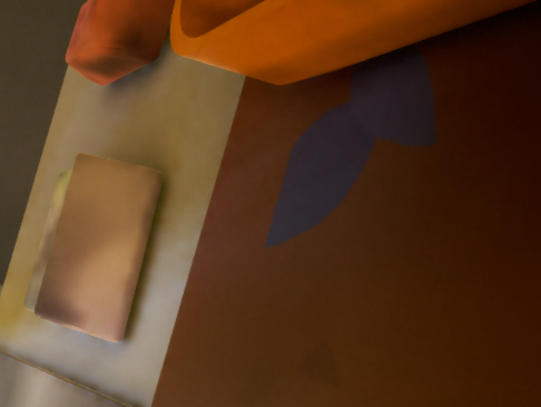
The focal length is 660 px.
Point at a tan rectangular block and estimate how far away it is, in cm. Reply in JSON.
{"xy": [108, 226], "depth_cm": 19.2}
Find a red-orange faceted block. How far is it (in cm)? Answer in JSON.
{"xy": [137, 29], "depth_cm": 22.4}
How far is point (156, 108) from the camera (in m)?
0.216
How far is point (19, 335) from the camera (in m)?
0.273
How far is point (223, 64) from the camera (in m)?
0.113
